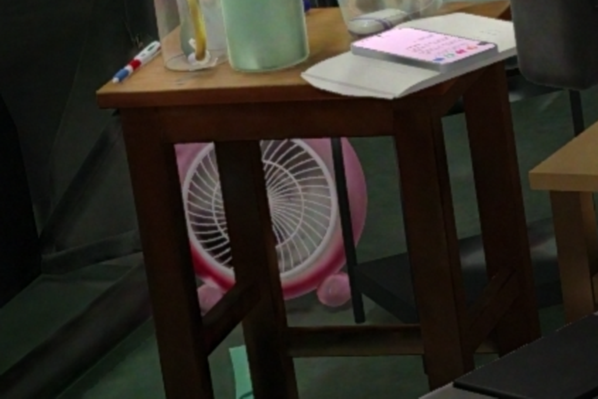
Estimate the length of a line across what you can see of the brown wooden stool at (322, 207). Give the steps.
Real size: about 41.1 cm
Edge pixels: (140, 233), (520, 179)
Size in pixels = sqrt((520 - 140)^2 + (233 - 179)^2) = 384 px
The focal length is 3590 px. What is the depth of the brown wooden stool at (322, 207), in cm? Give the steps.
Depth = focal length * real size / size in pixels = 3590 * 41.1 / 384 = 384.2 cm
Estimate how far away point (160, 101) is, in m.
3.621
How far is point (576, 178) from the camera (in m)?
3.827
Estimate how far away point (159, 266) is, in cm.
368.5
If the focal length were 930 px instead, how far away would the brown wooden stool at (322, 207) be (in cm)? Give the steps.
Depth = focal length * real size / size in pixels = 930 * 41.1 / 384 = 99.5 cm
